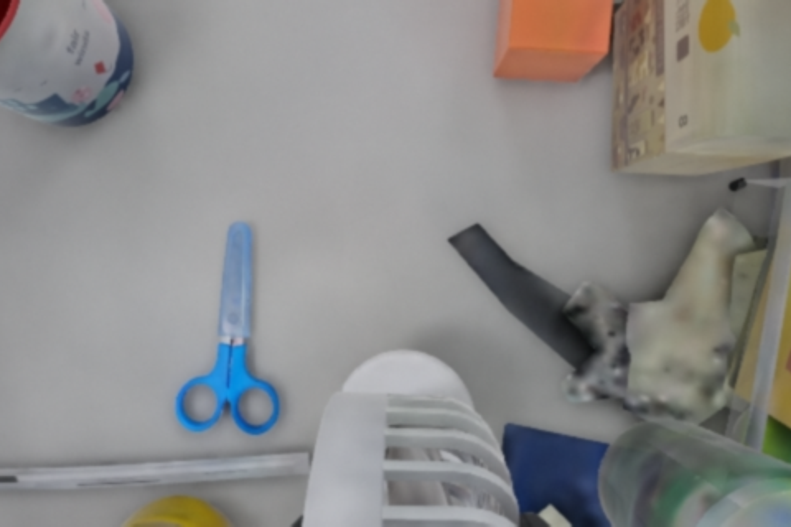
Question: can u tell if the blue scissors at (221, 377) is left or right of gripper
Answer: left

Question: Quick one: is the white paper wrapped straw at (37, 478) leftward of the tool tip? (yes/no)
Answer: Yes.

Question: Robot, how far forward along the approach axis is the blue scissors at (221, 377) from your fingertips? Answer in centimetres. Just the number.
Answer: 20.1

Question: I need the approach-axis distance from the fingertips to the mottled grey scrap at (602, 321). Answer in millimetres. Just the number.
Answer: 210

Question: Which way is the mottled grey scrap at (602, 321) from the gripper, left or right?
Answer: right

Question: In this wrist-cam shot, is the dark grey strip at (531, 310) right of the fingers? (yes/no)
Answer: Yes.

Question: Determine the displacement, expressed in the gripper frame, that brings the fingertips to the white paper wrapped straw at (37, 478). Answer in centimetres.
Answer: left by 21.9, then down by 12.5, then forward by 18.0

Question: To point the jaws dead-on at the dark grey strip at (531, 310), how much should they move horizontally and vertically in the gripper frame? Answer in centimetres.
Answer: right by 7.0, then down by 3.1

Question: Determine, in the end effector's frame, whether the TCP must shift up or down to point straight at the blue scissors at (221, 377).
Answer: down

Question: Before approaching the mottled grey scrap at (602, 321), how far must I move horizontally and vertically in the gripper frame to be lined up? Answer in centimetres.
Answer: right by 11.0, then down by 3.5

